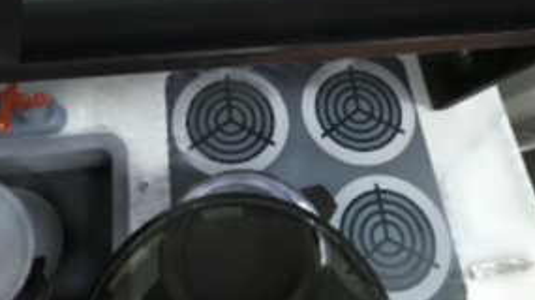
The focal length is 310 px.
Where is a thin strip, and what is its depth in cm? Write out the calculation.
Position in the image: (507, 269)
Opposite edges: (469, 272), (534, 262)
Size in pixels = √((534 - 469)² + (272 - 262)²) = 66 px
Actual size ≈ 6.2 cm
Distance = focal length × actual size / size in pixels = 310 × 6.2 / 66 = 29.1 cm
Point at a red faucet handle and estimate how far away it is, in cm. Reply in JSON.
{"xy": [10, 98], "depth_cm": 24.8}
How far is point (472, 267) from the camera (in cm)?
27.7
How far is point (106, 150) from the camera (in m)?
0.302
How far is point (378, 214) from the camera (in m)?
0.291
